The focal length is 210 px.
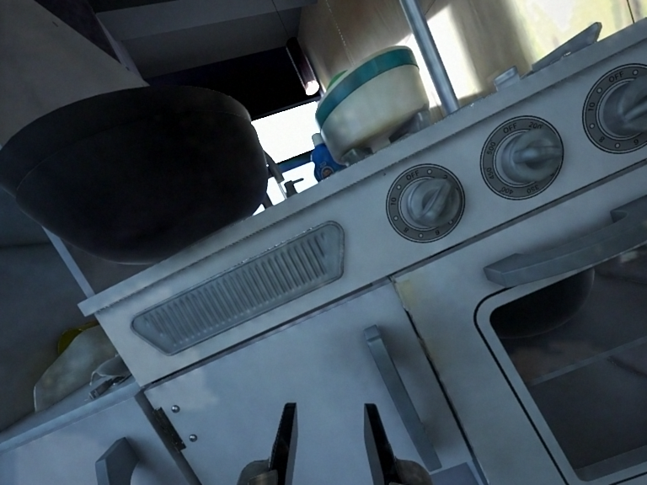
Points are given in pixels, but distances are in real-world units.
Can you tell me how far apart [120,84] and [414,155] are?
1.591ft

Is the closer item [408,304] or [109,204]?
[109,204]

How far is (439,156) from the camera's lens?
153 millimetres

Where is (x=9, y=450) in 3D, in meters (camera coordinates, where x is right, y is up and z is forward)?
(-0.292, -0.194, 0.193)

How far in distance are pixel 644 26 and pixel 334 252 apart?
25.0 cm

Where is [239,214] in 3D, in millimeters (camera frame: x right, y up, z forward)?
(-67, 23, 166)

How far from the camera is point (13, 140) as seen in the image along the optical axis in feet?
0.320

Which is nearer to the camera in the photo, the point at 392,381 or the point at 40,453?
the point at 392,381

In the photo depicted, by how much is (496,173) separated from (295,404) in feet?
0.667

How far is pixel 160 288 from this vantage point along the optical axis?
0.171 m

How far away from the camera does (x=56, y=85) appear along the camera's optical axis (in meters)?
0.237

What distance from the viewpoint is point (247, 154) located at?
0.154m

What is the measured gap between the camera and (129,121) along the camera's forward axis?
0.107 metres

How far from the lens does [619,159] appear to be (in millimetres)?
149

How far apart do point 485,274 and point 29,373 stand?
56.4 cm

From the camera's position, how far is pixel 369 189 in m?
0.157

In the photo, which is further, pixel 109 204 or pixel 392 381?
pixel 392 381

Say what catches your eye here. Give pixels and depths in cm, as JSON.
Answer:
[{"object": "white pot", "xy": [359, 115], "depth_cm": 19.8}, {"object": "black bowl", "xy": [27, 140], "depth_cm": 9.8}]
